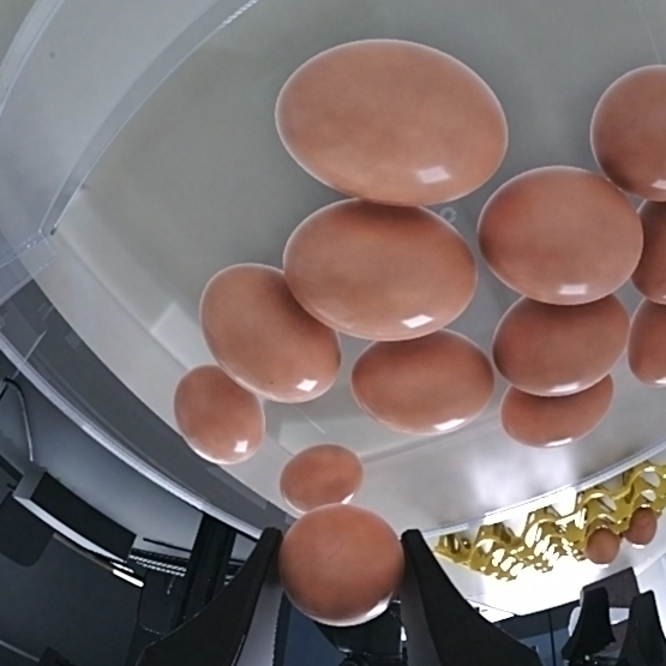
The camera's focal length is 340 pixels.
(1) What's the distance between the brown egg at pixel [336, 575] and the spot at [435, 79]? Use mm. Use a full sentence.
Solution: As the crow flies, the brown egg at pixel [336, 575] to the spot at [435, 79] is 117 millimetres.
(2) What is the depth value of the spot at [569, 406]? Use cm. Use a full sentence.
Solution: From the viewpoint of this photo, the spot at [569, 406] is 11.4 centimetres away.
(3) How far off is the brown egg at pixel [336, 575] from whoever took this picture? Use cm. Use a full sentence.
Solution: From the lens, the brown egg at pixel [336, 575] is about 7.5 centimetres away.
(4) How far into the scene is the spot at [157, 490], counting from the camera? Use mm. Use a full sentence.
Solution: From the viewpoint of this photo, the spot at [157, 490] is 333 millimetres away.
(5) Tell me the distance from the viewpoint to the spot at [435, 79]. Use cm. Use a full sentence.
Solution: Looking through the camera, the spot at [435, 79] is about 5.1 centimetres away.
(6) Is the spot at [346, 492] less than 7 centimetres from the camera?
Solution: no
